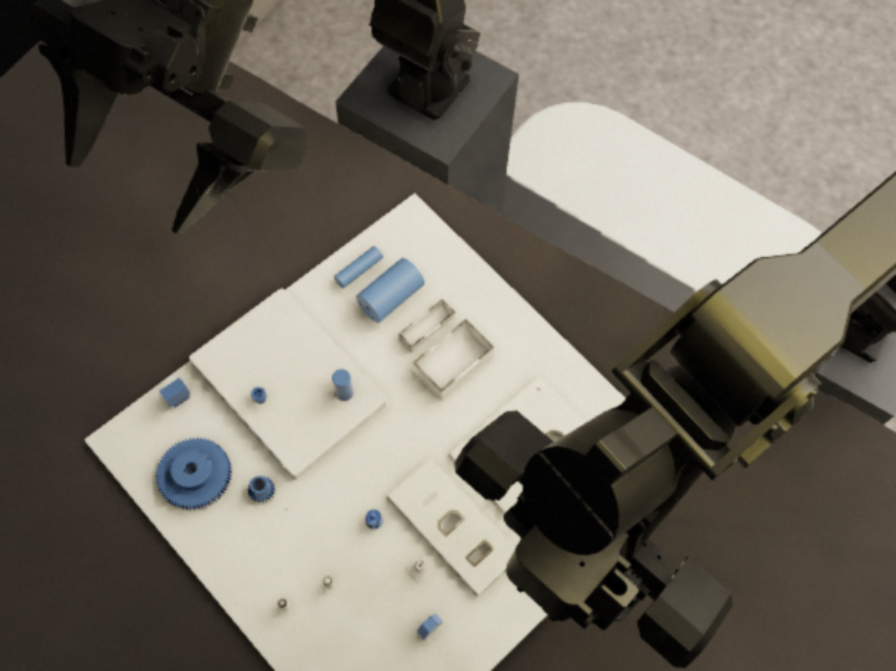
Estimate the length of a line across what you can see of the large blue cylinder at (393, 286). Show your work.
Physical span ≈ 6.4 cm
Endpoints: (364, 311), (417, 268)
Apparent span = √((417 − 364)² + (311 − 268)²) = 68 px
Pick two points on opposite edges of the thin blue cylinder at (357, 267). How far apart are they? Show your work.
Physical span ≈ 5.2 cm
Endpoints: (337, 283), (380, 250)
Apparent span = √((380 − 337)² + (283 − 250)²) = 54 px
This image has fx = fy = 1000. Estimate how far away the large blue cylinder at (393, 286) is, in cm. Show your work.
Depth = focal length × physical span / apparent span = 1000 × 6.4 / 68 = 94.1 cm
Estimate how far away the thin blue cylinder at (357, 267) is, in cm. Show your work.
Depth = focal length × physical span / apparent span = 1000 × 5.2 / 54 = 96.3 cm
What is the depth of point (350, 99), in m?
1.042
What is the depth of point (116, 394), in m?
0.896
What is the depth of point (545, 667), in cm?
82.8
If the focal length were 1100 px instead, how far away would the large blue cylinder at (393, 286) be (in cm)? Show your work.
Depth = focal length × physical span / apparent span = 1100 × 6.4 / 68 = 103.5 cm
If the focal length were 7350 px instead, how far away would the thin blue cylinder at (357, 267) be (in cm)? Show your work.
Depth = focal length × physical span / apparent span = 7350 × 5.2 / 54 = 707.8 cm
